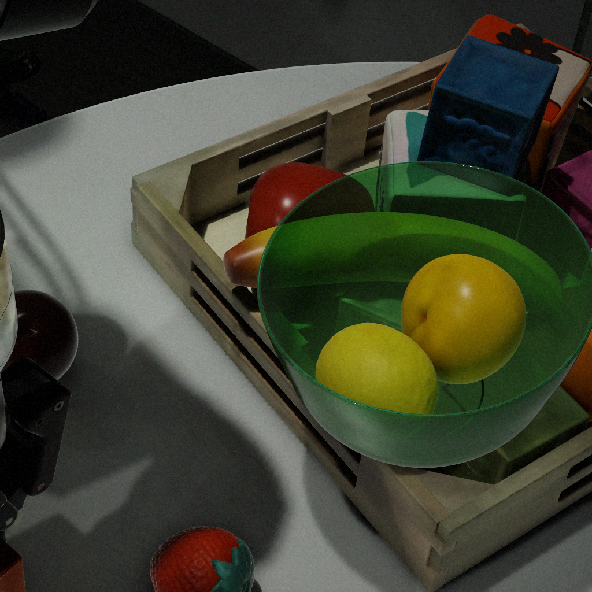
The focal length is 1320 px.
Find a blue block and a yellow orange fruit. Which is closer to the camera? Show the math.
Blue block: pixel (502, 126), depth: about 69.3 cm
Yellow orange fruit: pixel (469, 296), depth: about 60.7 cm
Depths: 60.7 < 69.3
Closer to the camera: yellow orange fruit
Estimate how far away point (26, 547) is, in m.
0.640
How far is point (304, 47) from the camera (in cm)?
198.1
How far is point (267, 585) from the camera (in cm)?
63.5
